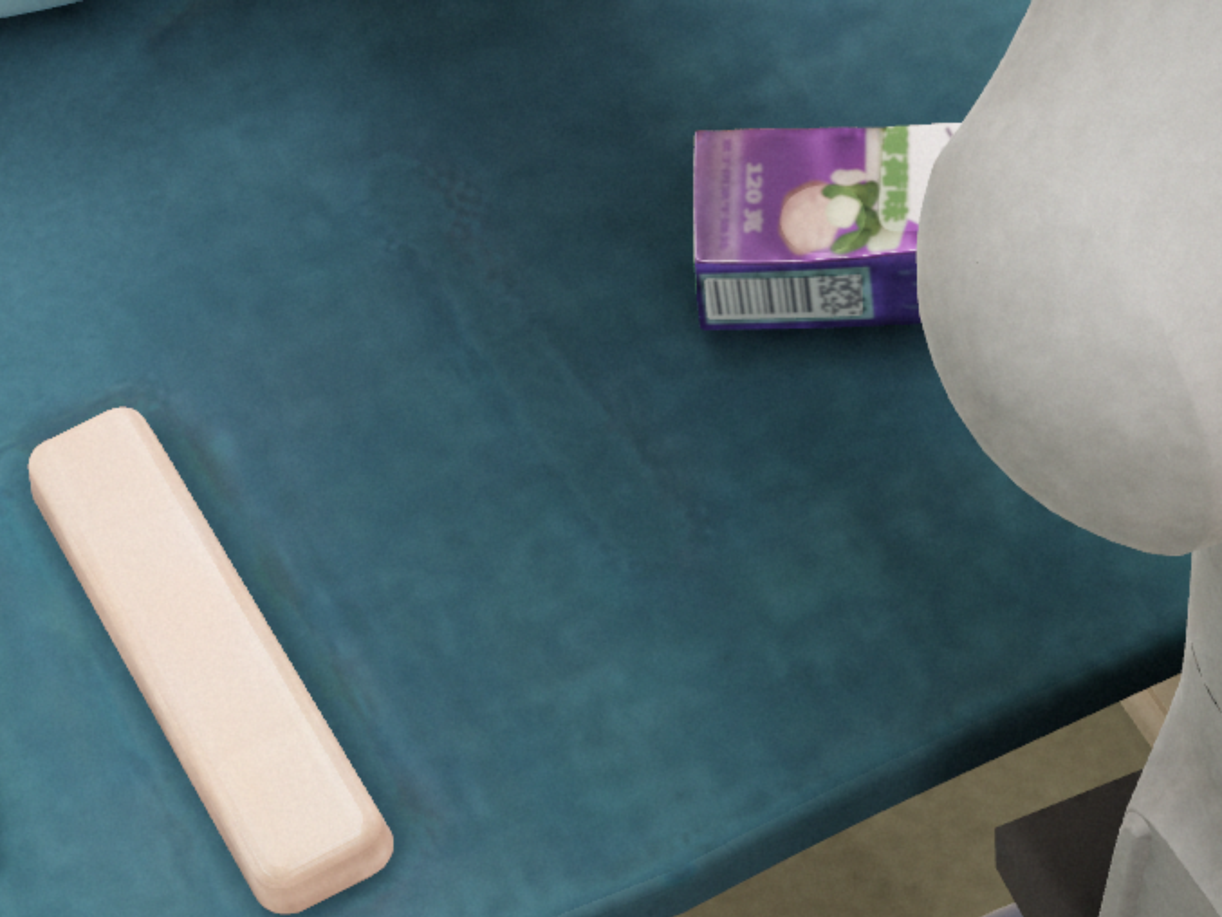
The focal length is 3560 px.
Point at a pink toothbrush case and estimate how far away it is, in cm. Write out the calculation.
Position in the image: (130, 533)
Endpoints: (142, 694), (268, 624)
Size in the image = √((268 − 142)² + (694 − 624)²) = 144 px
Physical size ≈ 4.5 cm
Distance = focal length × physical size ÷ size in the image = 3560 × 4.5 ÷ 144 = 111.2 cm
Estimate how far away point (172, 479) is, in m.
1.138
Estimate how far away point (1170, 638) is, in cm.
106.8
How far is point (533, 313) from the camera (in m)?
1.173
